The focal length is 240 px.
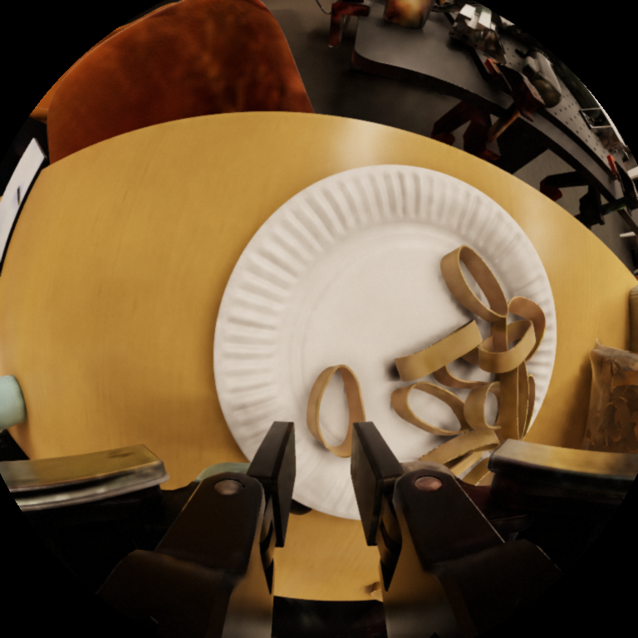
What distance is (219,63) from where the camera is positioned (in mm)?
217

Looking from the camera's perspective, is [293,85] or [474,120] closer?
[474,120]

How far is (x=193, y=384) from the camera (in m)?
0.135

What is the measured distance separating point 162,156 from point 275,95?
21.2 centimetres

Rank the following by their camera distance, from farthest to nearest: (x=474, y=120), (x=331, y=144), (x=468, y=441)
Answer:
(x=474, y=120)
(x=331, y=144)
(x=468, y=441)

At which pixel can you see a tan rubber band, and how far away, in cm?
(352, 391), 12.5 cm

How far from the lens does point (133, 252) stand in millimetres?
134

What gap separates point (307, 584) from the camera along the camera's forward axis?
139 mm

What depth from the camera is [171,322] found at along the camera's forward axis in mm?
134

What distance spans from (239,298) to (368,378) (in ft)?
0.267

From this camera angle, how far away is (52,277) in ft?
0.439

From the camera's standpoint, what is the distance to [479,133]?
0.173 m

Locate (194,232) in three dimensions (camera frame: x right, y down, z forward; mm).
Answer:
(-78, -55, 133)

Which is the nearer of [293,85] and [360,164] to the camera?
[360,164]

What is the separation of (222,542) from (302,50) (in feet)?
6.139

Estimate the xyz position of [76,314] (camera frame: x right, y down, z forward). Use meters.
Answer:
(-0.207, -0.004, 0.134)

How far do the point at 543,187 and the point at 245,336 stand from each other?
1.947 ft

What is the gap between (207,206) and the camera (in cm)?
13.3
